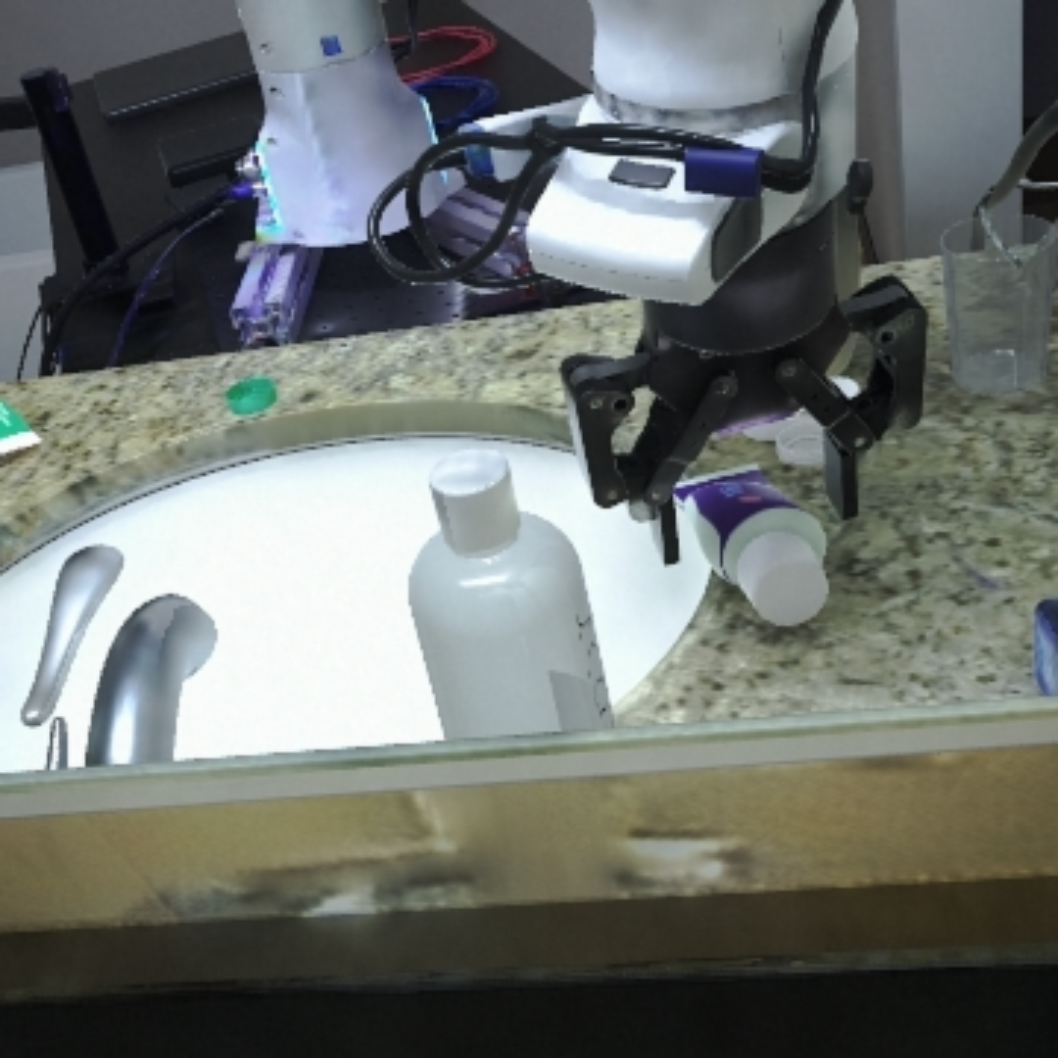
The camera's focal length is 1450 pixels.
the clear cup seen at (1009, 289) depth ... 0.678 metres
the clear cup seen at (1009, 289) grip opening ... 0.048 metres
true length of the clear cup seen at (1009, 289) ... 0.089 metres
